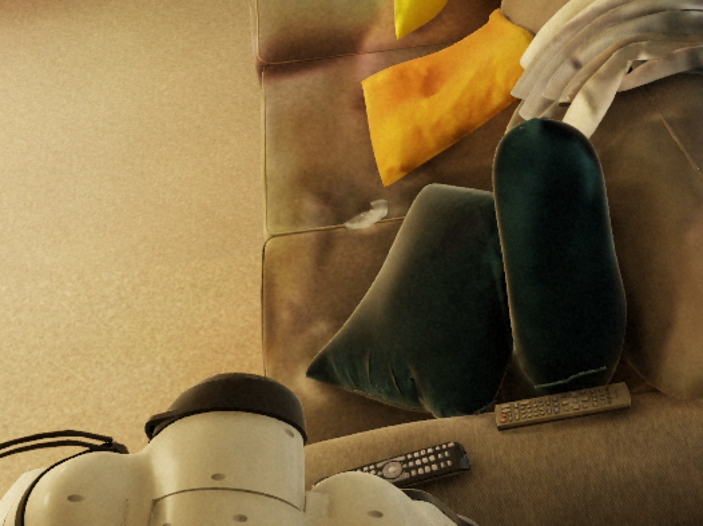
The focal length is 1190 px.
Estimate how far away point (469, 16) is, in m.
2.641
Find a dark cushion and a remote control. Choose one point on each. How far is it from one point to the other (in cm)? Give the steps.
Dark cushion: pixel (556, 248), depth ≈ 170.1 cm
Remote control: pixel (572, 410), depth ≈ 166.8 cm
Difference across the image ≈ 22.8 cm
Depth difference = 170.1 − 166.8 = 3.3 cm
Straight-line distance = √(difference across the image² + depth difference²) = √(22.8² + 3.3²) = 23.0 cm
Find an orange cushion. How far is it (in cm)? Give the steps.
Pixel: (433, 87)
Opposite edges: (370, 136), (530, 34)
Apparent size = √((530 − 370)² + (136 − 34)²) = 190 px
Physical size ≈ 37.5 cm
Distance = focal length × physical size / apparent size = 1190 × 37.5 / 190 = 234.9 cm
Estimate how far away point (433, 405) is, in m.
1.761
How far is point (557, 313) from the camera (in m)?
1.675
